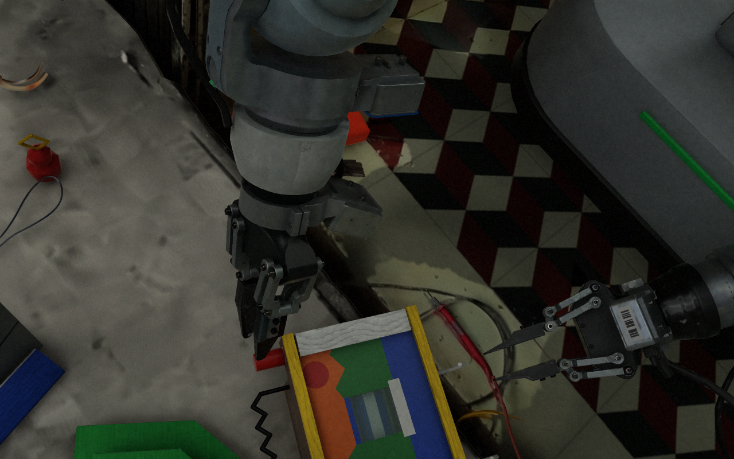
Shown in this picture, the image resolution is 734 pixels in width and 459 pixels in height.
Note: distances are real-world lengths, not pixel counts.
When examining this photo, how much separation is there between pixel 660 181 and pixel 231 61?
0.626 metres

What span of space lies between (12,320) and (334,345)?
26.2cm

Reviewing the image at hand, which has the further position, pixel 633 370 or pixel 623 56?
pixel 623 56

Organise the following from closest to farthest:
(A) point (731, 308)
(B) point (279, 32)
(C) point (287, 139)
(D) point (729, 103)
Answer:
1. (B) point (279, 32)
2. (C) point (287, 139)
3. (A) point (731, 308)
4. (D) point (729, 103)

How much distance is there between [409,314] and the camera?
59.8 centimetres

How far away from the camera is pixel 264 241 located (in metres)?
0.455

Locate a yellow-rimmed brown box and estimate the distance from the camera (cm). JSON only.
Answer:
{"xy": [305, 441], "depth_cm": 54.3}

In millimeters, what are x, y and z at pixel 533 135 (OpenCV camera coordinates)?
(239, -135, 918)

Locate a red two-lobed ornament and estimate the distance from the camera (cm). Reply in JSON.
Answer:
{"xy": [38, 168], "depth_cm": 61.5}

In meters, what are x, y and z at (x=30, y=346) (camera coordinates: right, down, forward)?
(-0.290, 0.101, 0.551)

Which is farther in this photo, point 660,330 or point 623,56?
point 623,56

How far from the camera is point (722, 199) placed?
0.742 m

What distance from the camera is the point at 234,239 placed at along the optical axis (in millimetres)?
484

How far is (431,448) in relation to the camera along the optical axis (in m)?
0.558

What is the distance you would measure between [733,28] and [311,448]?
2.186 feet

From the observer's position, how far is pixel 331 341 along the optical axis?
0.572 meters

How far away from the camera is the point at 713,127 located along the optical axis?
73.1cm

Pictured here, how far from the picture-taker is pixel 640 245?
872 millimetres

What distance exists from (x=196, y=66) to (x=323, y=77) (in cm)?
7.8
